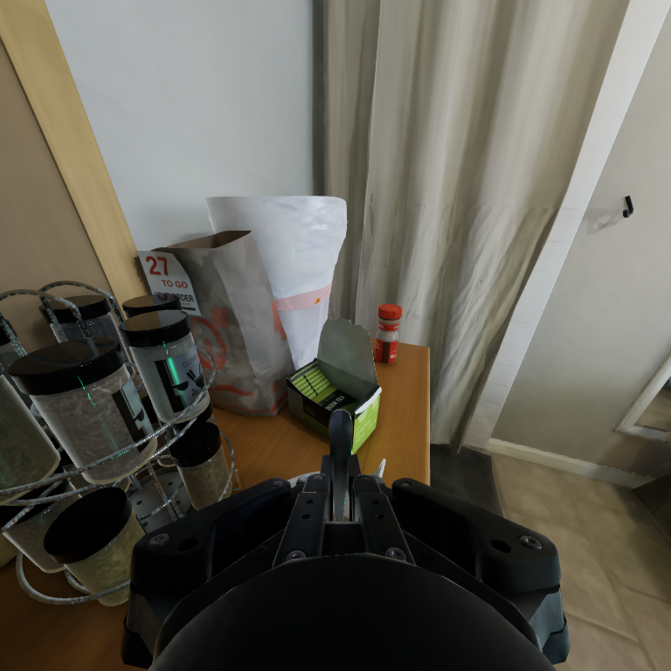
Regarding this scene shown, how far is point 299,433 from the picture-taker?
381 mm

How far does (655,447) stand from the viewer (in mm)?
1112

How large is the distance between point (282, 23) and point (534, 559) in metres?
1.162

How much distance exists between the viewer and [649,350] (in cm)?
97.5

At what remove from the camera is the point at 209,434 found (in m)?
0.247

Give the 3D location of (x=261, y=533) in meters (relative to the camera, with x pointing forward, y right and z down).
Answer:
(0.110, -0.034, 0.090)

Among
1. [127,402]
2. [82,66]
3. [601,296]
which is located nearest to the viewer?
[127,402]

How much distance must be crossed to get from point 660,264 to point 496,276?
555 mm

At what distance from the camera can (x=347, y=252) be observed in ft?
3.408

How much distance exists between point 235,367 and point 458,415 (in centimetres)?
118.7

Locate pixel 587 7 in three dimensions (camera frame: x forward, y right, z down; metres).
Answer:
(0.622, 0.649, -0.845)

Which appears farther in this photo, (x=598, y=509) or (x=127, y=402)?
(x=598, y=509)

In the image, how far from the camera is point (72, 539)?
16.6 cm

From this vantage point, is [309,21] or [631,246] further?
[631,246]

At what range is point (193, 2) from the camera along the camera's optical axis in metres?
0.457

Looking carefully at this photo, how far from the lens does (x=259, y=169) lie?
27.46 inches

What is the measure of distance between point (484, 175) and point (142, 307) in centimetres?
99.1

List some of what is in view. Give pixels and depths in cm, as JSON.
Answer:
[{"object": "green tea box", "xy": [332, 380], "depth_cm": 41.9}, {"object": "spice jar", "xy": [105, 565], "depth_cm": 17.8}, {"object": "metal spice rack", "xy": [148, 498], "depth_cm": 28.2}]
